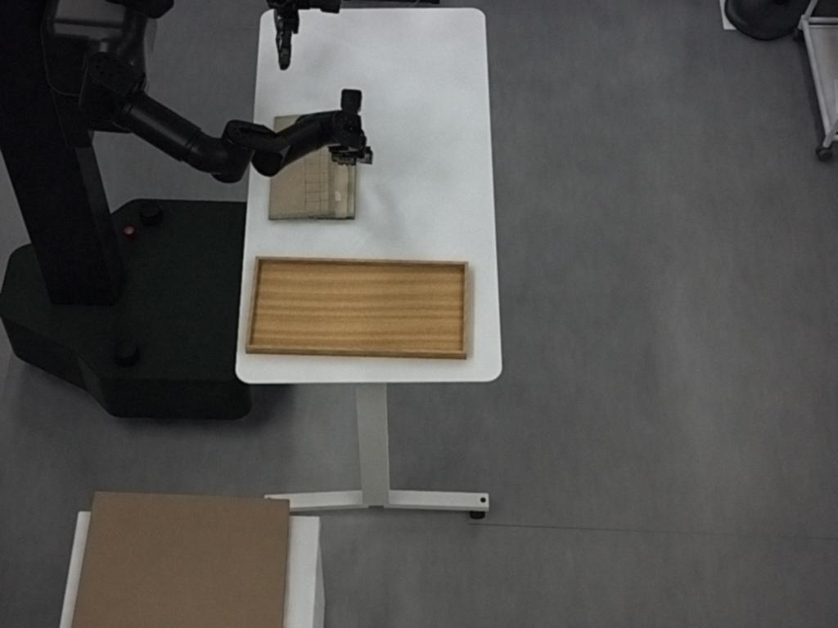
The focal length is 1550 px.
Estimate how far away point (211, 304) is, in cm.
415.7
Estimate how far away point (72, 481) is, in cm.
421.2
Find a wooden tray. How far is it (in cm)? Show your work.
Location: (457, 353)
Edges: (244, 348), (463, 354)
Apparent size = √((463 − 244)² + (354 − 348)²) = 219 px
Physical size ≈ 49.2 cm
Distance = focal length × physical size / apparent size = 1550 × 49.2 / 219 = 348.2 cm
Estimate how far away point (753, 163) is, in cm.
492.0
